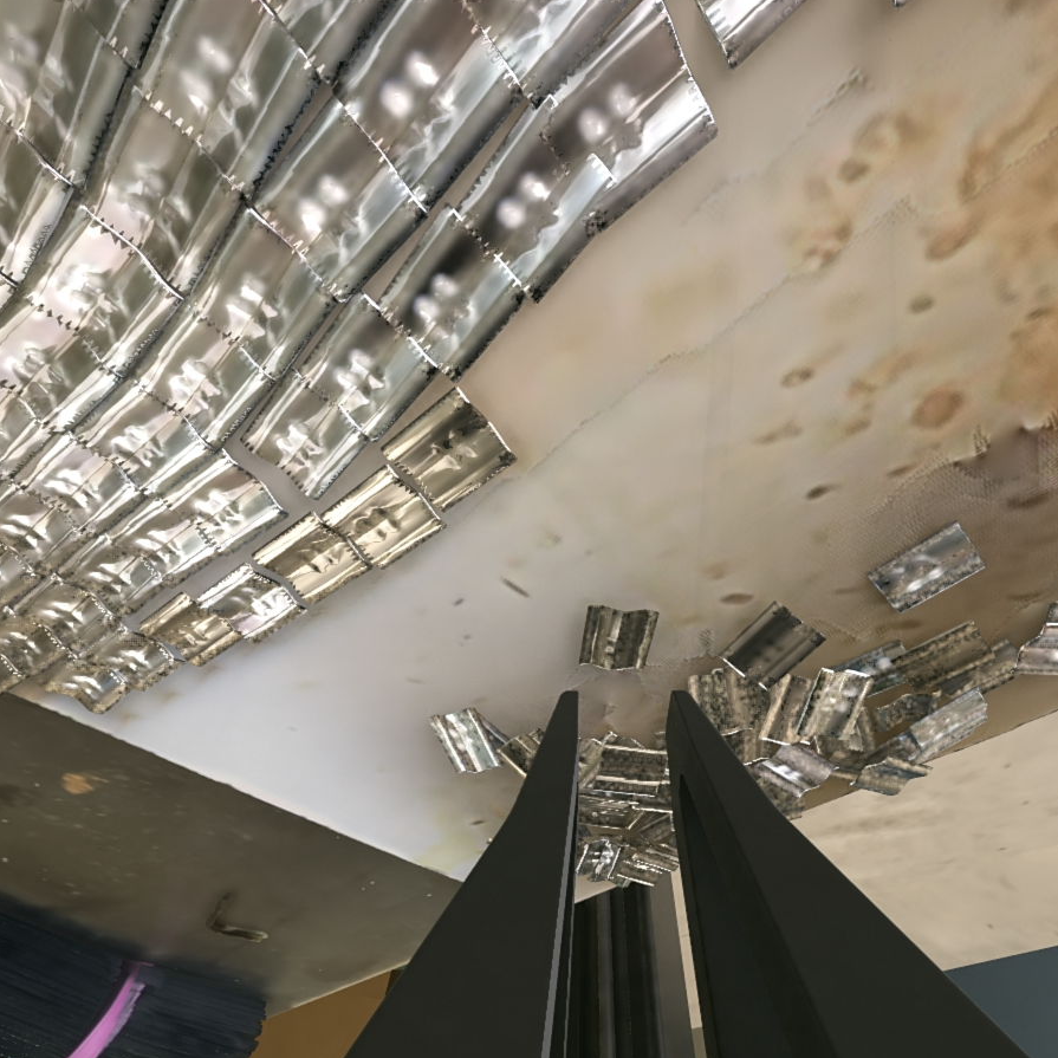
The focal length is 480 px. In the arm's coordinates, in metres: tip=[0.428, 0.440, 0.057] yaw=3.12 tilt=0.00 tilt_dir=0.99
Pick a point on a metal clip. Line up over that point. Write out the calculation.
Metal clip: at (960, 656)
Where the gripper would land: (619, 663)
Offset right in the picture ≈ 0.076 m
Offset up in the picture ≈ 0.003 m
Picture right, in the arm's axes = (cos(yaw), sin(yaw)) = (cos(3.12), sin(3.12)) = (-1.000, 0.022)
Picture up, in the arm's axes = (-sin(yaw), cos(yaw)) = (-0.022, -1.000)
Move = offset right × picture right + offset up × picture up = 0.076 × (-1.000, 0.022) + 0.003 × (-0.022, -1.000) = (-0.076, -0.001) m
Target = tip + move = (0.428, 0.440) + (-0.076, -0.001) = (0.352, 0.439) m
Distance to move = √((-0.076)² + (-0.001)²) = 0.076 m
Already lined up (within 0.02 m)? 0.076 ≥ 0.02, so no
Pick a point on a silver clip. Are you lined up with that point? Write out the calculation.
Silver clip: at (109, 432)
Where the gripper would land: (619, 663)
Offset right in the picture ≈ -0.087 m
Offset up in the picture ≈ 0.054 m
Picture right, in the arm's axes = (cos(yaw), sin(yaw)) = (cos(3.12), sin(3.12)) = (-1.000, 0.022)
Picture up, in the arm's axes = (-sin(yaw), cos(yaw)) = (-0.022, -1.000)
Move = offset right × picture right + offset up × picture up = -0.087 × (-1.000, 0.022) + 0.054 × (-0.022, -1.000) = (0.086, -0.056) m
Target = tip + move = (0.428, 0.440) + (0.086, -0.056) = (0.514, 0.384) m
Distance to move = √(0.086² + (-0.056)²) = 0.103 m
Lined up (within 0.02 m)? 0.103 ≥ 0.02, so no
